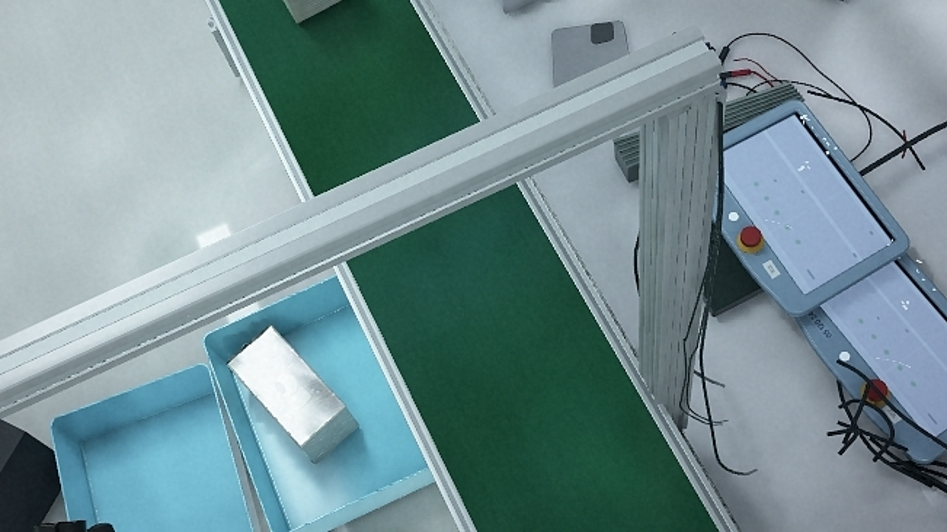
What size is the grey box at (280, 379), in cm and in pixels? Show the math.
Physical span ≈ 19.0 cm
Edges: (248, 343), (338, 444)
Apparent span = sqrt((338 - 248)^2 + (444 - 343)^2) = 135 px
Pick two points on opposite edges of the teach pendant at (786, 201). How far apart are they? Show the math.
Physical span ≈ 29.8 cm
Edges: (731, 130), (852, 285)
Apparent span = sqrt((852 - 731)^2 + (285 - 130)^2) = 197 px
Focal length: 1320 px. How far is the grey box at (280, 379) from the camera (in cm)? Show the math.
Depth = focal length * physical span / apparent span = 1320 * 19.0 / 135 = 185.8 cm
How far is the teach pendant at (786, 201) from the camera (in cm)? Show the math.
Depth = focal length * physical span / apparent span = 1320 * 29.8 / 197 = 199.7 cm
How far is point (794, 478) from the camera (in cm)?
184.3
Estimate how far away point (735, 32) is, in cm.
218.2
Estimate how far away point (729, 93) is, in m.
2.13
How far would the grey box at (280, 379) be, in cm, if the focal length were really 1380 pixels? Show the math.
Depth = focal length * physical span / apparent span = 1380 * 19.0 / 135 = 194.2 cm
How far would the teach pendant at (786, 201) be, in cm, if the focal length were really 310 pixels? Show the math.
Depth = focal length * physical span / apparent span = 310 * 29.8 / 197 = 46.9 cm
